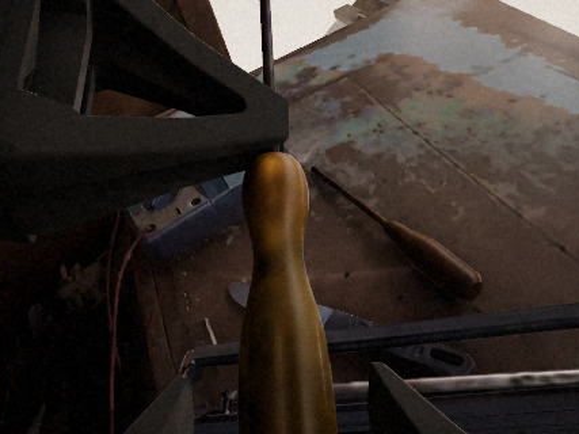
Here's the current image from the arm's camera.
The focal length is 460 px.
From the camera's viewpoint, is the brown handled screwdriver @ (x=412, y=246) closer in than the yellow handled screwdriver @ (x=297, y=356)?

No

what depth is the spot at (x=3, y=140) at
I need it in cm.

Approximately 9.3 cm

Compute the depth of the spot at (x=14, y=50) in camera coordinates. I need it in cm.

Approximately 9.9 cm

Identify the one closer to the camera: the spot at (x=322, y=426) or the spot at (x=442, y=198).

The spot at (x=322, y=426)

